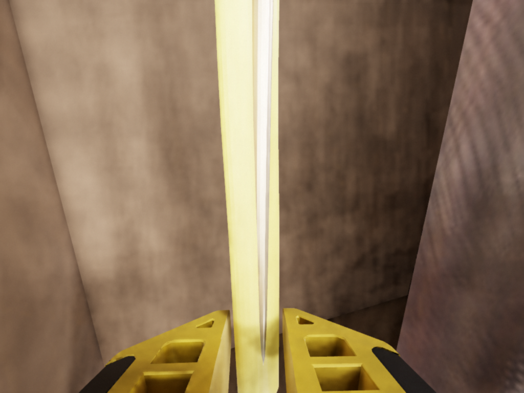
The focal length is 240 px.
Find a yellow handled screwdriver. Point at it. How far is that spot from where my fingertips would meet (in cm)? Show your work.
Where the fingertips would meet: pixel (256, 317), depth ~ 8.9 cm
Yellow handled screwdriver: pixel (238, 64), depth ~ 5.6 cm
Ahead = object depth - fingertip depth = 5.6 - 8.9 = -3.3 cm
Right of the fingertips ~ -0.3 cm
Down from the fingertips ~ -7.5 cm
Distance = sqrt(ahead**2 + right**2 + down**2) = sqrt((-3.3)**2 + (-0.3)**2 + (-7.5)**2) = 8.2 cm
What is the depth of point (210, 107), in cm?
19.0
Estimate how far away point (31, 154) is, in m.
0.144
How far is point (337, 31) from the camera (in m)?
0.206
